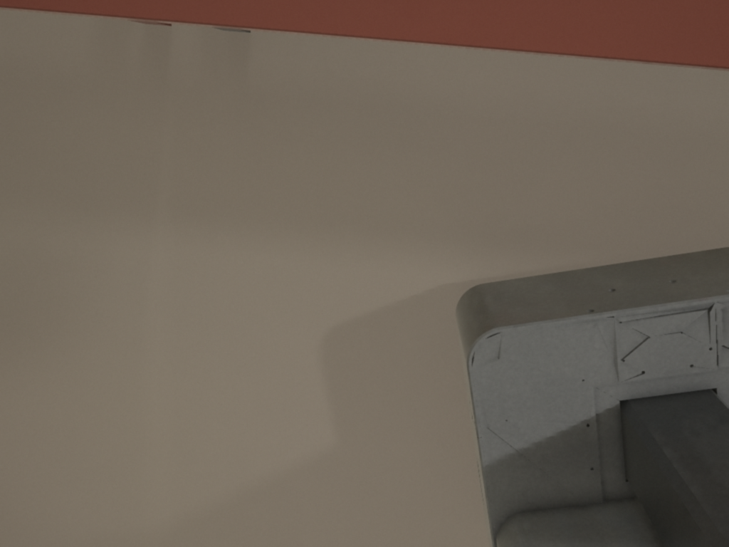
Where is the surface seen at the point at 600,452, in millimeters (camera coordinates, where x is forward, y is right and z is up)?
(891, 315, -239)

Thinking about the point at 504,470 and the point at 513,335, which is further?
the point at 504,470

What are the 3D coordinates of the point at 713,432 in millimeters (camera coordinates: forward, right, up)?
(765, 400, -182)

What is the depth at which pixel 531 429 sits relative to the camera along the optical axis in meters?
0.883

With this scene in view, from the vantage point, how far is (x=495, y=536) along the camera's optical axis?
0.933 metres

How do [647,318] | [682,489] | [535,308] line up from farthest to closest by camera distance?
[535,308] > [647,318] > [682,489]

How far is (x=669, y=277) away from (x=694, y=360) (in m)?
0.124

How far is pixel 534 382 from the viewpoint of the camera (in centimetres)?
86.4

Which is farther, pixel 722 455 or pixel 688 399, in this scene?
pixel 688 399

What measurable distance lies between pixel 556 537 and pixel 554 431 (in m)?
0.134

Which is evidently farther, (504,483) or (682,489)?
(504,483)

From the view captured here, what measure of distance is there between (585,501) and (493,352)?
255mm

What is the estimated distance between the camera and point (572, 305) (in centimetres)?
87.3

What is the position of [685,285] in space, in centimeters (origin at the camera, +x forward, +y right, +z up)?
(87.1, 41.9, -1.6)

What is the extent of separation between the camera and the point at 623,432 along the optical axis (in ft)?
2.856

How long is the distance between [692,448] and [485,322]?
279 millimetres

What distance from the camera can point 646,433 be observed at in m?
0.793

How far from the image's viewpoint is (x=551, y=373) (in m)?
0.859

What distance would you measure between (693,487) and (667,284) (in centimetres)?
29.7

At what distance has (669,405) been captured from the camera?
0.836 m

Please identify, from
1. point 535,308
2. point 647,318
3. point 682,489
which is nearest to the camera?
point 682,489

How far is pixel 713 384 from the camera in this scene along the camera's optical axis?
85.5cm

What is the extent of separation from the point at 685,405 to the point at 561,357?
0.159 m
